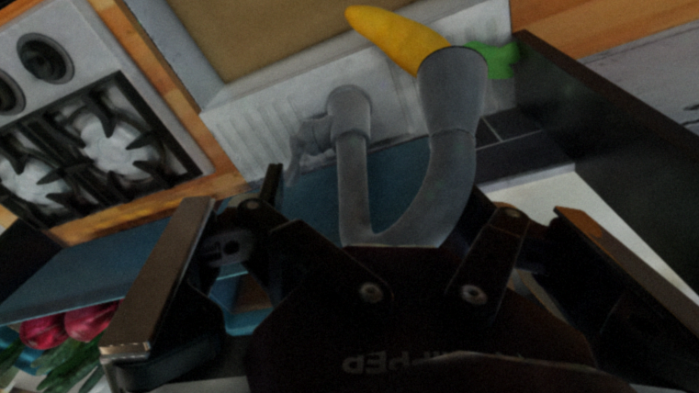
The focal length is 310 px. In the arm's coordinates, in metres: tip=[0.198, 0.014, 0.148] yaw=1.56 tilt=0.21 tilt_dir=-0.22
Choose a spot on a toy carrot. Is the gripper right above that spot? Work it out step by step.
Toy carrot: pixel (414, 44)
Spot straight below the gripper: (350, 68)
Error right in the image ≈ 0.049 m
Error up in the image ≈ 0.036 m
Image right, in the arm's axes = (cos(yaw), sin(yaw)) = (cos(1.56), sin(1.56)) = (0.011, 1.000)
Image up, in the arm's axes = (-sin(yaw), cos(yaw)) = (-1.000, 0.011)
Move = error right · image right + error up · image up = 0.049 · (0.011, 1.000) + 0.036 · (-1.000, 0.011) = (-0.035, 0.049) m
Target = tip + move = (0.198, 0.014) + (-0.035, 0.049) = (0.163, 0.063) m
Distance to move = √((-0.035)² + 0.049²) = 0.060 m
Lined up (within 0.02 m)? 0.060 ≥ 0.02, so no
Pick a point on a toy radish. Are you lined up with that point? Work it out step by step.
Toy radish: pixel (44, 329)
Spot straight below the gripper: (350, 68)
Error right in the image ≈ -0.299 m
Error up in the image ≈ -0.244 m
Image right, in the arm's axes = (cos(yaw), sin(yaw)) = (cos(1.56), sin(1.56)) = (0.011, 1.000)
Image up, in the arm's axes = (-sin(yaw), cos(yaw)) = (-1.000, 0.011)
Move = error right · image right + error up · image up = -0.299 · (0.011, 1.000) + (-0.244) · (-1.000, 0.011) = (0.241, -0.302) m
Target = tip + move = (0.198, 0.014) + (0.241, -0.302) = (0.439, -0.288) m
Distance to move = √(0.241² + (-0.302)²) = 0.386 m
Lined up (within 0.02 m)? 0.386 ≥ 0.02, so no
